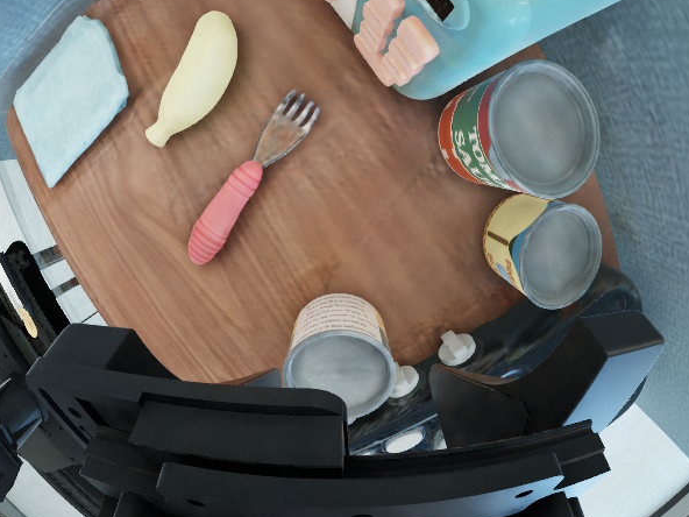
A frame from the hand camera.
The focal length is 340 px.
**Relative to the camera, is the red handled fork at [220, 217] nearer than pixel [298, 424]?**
No

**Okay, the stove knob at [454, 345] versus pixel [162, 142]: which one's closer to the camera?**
pixel [162, 142]

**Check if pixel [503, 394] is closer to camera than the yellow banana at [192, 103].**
Yes

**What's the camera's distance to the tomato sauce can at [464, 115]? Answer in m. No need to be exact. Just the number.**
0.16

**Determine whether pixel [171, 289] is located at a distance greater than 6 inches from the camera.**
Yes

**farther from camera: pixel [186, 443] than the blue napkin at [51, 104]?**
No

